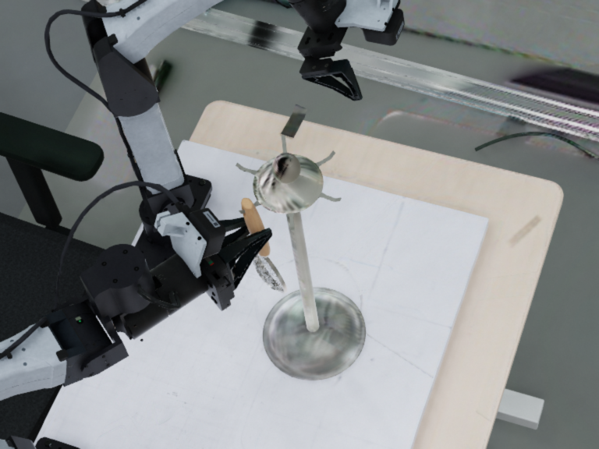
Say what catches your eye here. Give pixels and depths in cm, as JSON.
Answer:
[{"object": "round metal mesh strainer", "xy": [265, 252], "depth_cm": 149.6}, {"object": "silver metal stand", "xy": [317, 320], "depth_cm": 172.4}]

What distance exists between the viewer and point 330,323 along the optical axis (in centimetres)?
174.6

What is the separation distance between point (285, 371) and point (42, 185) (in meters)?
0.646

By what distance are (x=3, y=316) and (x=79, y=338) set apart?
735mm

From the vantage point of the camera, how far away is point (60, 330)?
138.4cm

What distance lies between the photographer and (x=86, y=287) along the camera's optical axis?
1333mm

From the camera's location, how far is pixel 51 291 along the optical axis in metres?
2.081

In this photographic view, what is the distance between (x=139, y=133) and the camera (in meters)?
1.609

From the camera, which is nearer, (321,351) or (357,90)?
(357,90)

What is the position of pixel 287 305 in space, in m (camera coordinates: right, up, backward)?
(-0.018, -0.118, -1.776)

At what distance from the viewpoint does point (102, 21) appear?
148.9 centimetres

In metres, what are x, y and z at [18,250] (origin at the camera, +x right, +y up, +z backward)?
(-0.490, -0.046, -2.132)

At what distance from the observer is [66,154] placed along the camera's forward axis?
6.509ft

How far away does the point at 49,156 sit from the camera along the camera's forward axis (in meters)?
1.985

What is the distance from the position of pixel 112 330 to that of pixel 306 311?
0.382 meters

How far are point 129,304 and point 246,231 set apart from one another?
18.9 centimetres

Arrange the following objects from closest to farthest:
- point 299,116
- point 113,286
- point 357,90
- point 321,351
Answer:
point 113,286, point 357,90, point 321,351, point 299,116
